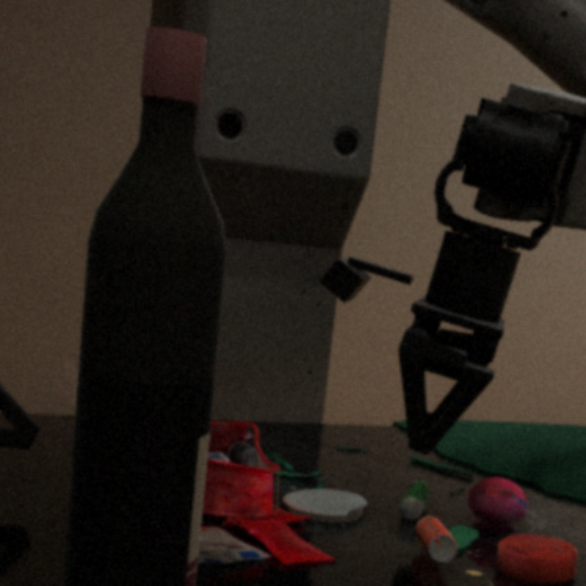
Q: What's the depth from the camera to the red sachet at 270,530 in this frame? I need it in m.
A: 0.657m.
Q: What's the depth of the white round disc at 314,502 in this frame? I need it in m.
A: 0.730m.
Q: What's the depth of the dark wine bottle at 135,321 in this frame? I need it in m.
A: 0.494m.
